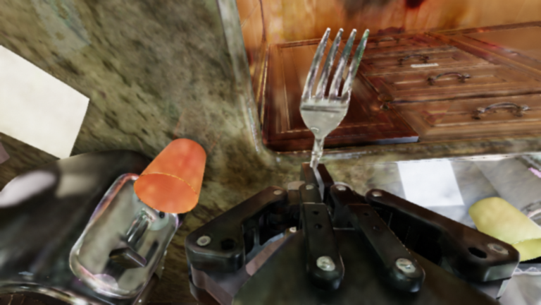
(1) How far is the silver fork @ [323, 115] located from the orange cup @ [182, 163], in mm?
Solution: Approx. 196 mm.
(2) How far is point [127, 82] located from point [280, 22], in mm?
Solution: Approx. 942 mm.
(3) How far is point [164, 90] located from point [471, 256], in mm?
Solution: Approx. 305 mm.
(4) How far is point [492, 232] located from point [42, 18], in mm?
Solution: Approx. 663 mm.
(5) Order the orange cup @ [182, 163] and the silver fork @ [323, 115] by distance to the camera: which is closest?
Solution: The silver fork.
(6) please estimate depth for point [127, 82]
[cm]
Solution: Approx. 26.6 cm.
